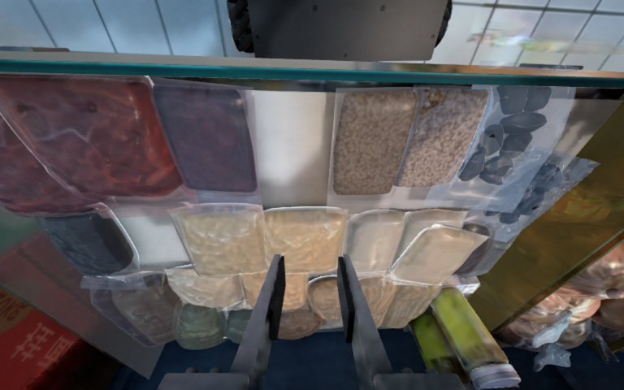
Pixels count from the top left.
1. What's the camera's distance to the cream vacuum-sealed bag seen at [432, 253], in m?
0.264 m from the camera.
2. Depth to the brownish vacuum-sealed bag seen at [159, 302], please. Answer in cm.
It's roughly 32.5 cm from the lens.
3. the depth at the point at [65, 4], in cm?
The point at [65, 4] sits about 70.2 cm away.
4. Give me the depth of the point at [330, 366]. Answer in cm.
About 47.9 cm.
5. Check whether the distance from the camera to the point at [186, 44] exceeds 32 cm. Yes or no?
Yes
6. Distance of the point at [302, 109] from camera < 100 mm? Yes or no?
No
